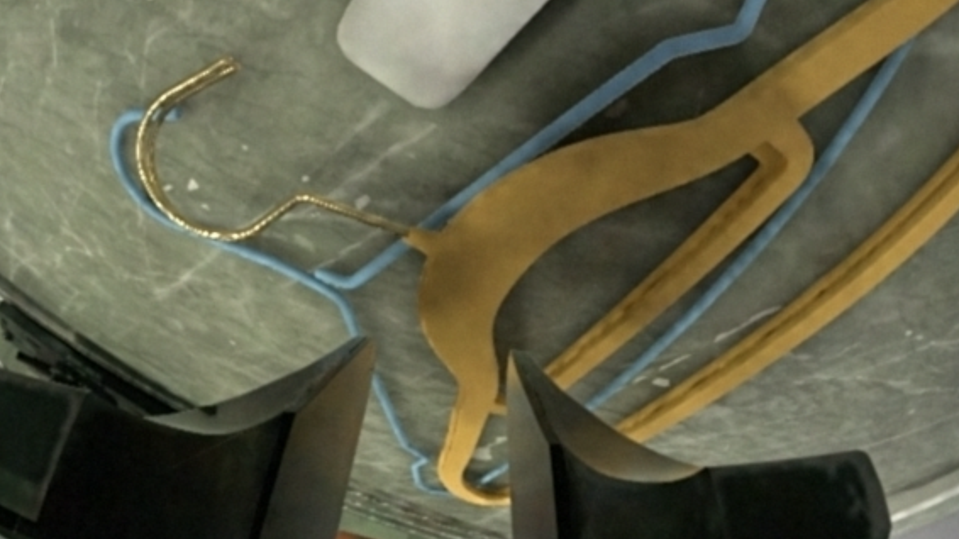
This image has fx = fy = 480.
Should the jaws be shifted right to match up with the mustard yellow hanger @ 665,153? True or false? true
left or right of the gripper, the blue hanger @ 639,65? right
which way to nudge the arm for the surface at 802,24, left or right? right
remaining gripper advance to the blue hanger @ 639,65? 1.7cm
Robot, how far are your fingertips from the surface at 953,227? 19.2cm
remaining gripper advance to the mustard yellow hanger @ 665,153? 1.0cm
